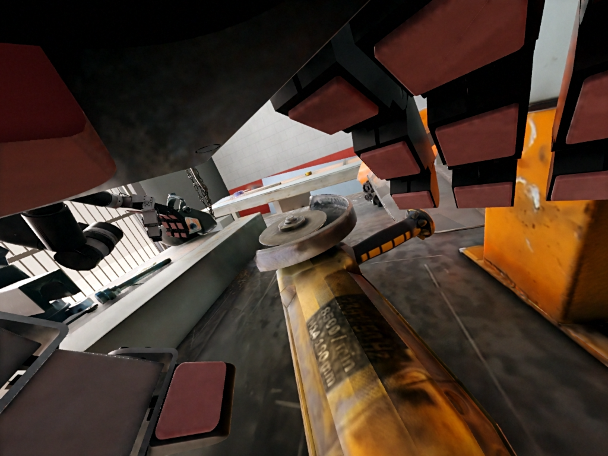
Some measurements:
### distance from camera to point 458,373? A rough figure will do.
16 cm

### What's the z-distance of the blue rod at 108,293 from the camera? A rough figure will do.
59 cm

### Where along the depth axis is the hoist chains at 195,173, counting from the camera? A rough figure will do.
108 cm

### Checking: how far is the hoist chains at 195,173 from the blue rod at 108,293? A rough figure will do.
74 cm

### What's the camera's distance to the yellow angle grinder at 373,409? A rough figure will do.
8 cm

